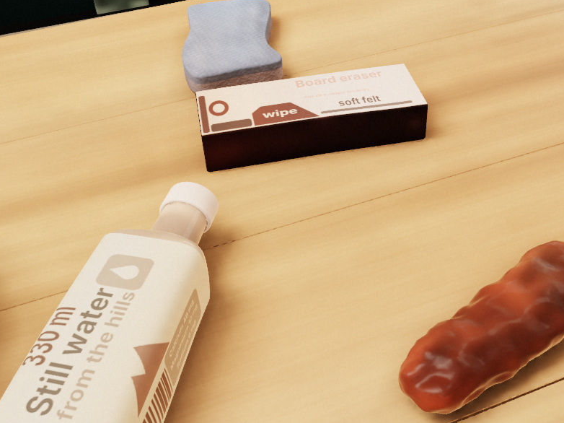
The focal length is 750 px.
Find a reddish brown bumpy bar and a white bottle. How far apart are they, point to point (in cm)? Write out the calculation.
Reddish brown bumpy bar: pixel (471, 354), depth ≈ 36.0 cm
White bottle: pixel (108, 369), depth ≈ 32.9 cm
Gap in the image plane ≈ 16.5 cm
Depth gap = 36.0 - 32.9 = 3.1 cm
Total distance = √(gap in the image plane² + depth gap²) = √(16.5² + 3.1²) = 16.8 cm
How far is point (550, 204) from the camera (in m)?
0.480
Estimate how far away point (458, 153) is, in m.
0.520
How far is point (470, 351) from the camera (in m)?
0.360
